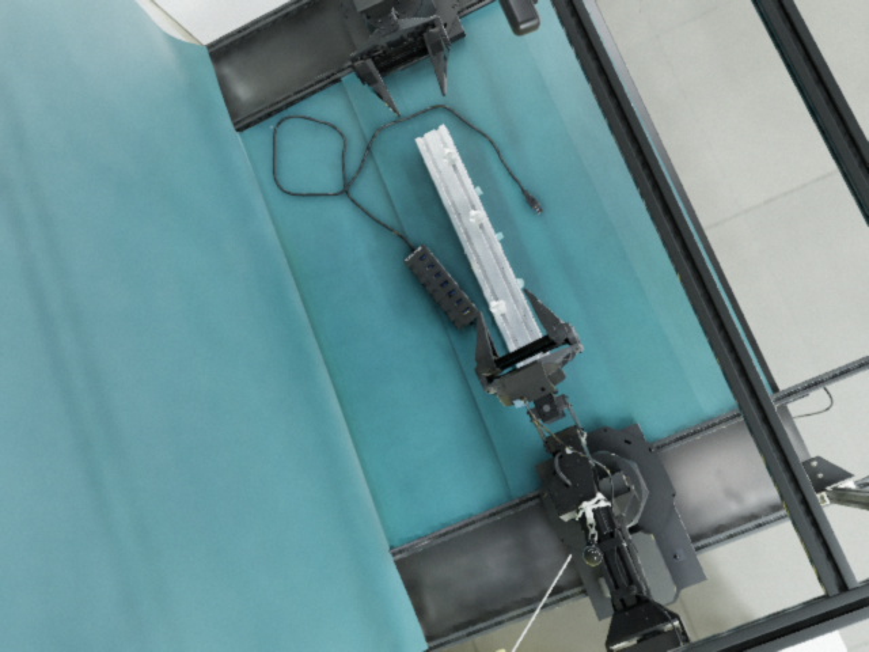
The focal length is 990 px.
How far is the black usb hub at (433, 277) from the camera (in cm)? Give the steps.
Physical size ≈ 17.4 cm
Endpoints: (412, 250), (472, 325)
Apparent size = sqrt((472 - 412)^2 + (325 - 250)^2) = 96 px
Depth = focal length * physical size / apparent size = 990 * 17.4 / 96 = 179.4 cm
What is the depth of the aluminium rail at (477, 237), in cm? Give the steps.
Physical size ≈ 6.2 cm
Endpoints: (461, 245), (494, 230)
Apparent size = sqrt((494 - 461)^2 + (245 - 230)^2) = 36 px
Depth = focal length * physical size / apparent size = 990 * 6.2 / 36 = 170.5 cm
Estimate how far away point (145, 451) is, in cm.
111.7
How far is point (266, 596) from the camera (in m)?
1.249
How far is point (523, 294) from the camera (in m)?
1.733
